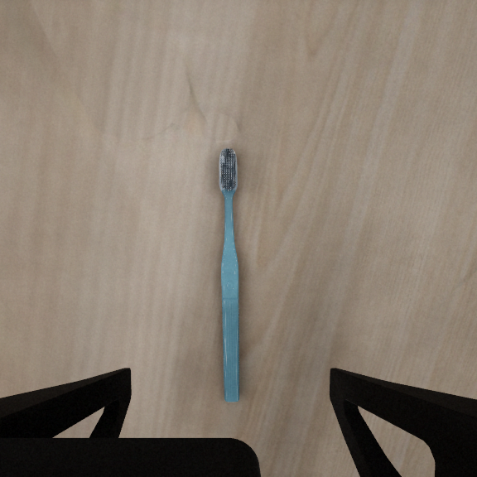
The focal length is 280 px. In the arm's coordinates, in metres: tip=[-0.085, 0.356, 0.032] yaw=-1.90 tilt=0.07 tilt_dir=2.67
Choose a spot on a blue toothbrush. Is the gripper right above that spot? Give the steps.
Blue toothbrush: at (230, 291)
Going straight down, the gripper lands at: (228, 315)
Offset right in the picture ≈ 0.001 m
Offset up in the picture ≈ 0.017 m
Picture right, in the arm's axes = (cos(yaw), sin(yaw)) = (cos(-1.90), sin(-1.90)) = (-0.323, -0.946)
Picture up, in the arm's axes = (-sin(yaw), cos(yaw)) = (0.946, -0.323)
Move = offset right × picture right + offset up × picture up = 0.001 × (-0.323, -0.946) + 0.017 × (0.946, -0.323) = (0.016, -0.006) m
Goal = tip + move = (-0.085, 0.356) + (0.016, -0.006) = (-0.069, 0.350) m
Length of the move = √(0.016² + (-0.006)²) = 0.017 m
Lined up (within 0.02 m)? 0.017 < 0.02, so yes
